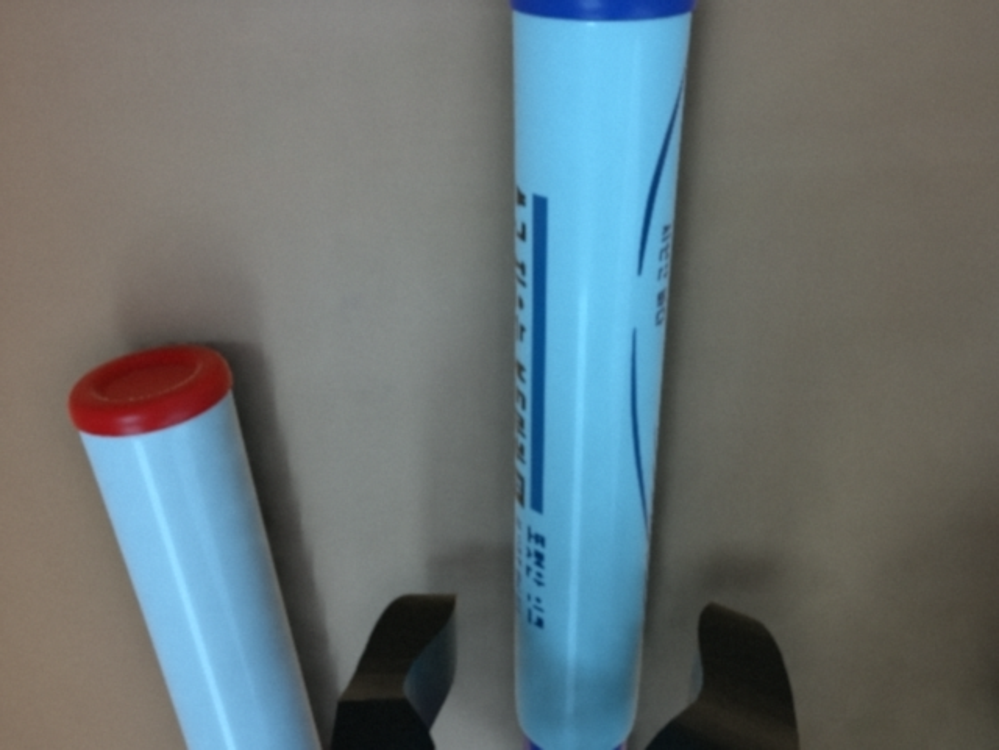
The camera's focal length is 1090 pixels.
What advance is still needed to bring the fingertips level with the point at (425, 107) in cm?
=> 1.6
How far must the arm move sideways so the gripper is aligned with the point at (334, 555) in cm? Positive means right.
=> -3.2
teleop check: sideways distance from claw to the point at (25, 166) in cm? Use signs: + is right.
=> -6.7
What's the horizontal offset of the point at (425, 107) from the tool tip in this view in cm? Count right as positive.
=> -1.7
